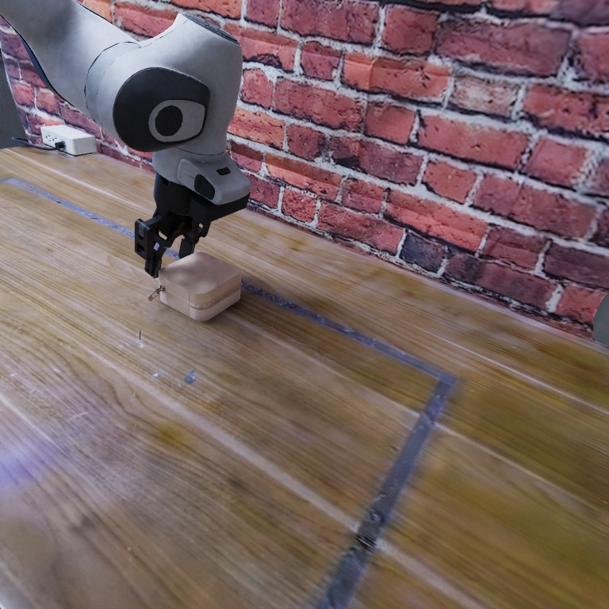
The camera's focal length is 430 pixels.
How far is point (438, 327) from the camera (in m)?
0.694
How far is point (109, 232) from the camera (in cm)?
82.5
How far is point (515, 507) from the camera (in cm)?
44.0
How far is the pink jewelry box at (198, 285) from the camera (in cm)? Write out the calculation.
Actual span ≈ 12.5 cm
Edge pixels: (159, 269), (237, 301)
Apparent span = √((237 − 159)² + (301 − 269)²) = 84 px
Depth = focal length × actual span / apparent span = 430 × 12.5 / 84 = 64.0 cm
